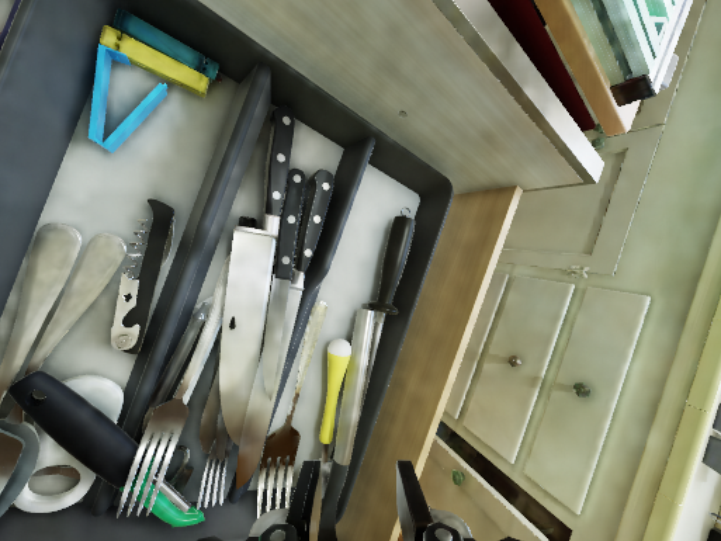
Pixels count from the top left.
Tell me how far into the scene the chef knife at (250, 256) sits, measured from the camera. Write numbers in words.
two hundred thirty-five millimetres
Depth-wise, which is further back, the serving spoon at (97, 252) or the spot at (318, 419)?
the spot at (318, 419)
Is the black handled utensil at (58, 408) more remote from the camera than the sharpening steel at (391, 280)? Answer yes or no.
no
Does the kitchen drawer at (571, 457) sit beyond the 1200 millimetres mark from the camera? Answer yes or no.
no
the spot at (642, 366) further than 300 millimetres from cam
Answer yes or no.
yes
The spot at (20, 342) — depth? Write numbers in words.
one hundred seventy-five millimetres
